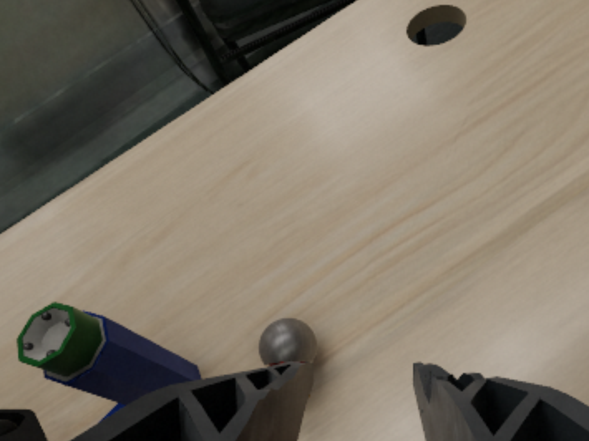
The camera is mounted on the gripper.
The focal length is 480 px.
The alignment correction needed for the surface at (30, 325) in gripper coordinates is 15.8 centimeters left and 2.2 centimeters down.
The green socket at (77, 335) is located 17.3 centimeters from the end effector's fingertips.
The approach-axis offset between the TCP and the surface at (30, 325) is 11.7 centimeters.
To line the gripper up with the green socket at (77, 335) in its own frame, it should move 13.2 centimeters left and 2.5 centimeters down.
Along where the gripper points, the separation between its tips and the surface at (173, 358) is 17.0 centimeters.
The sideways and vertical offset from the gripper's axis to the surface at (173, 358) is 11.4 centimeters left and 5.7 centimeters down.
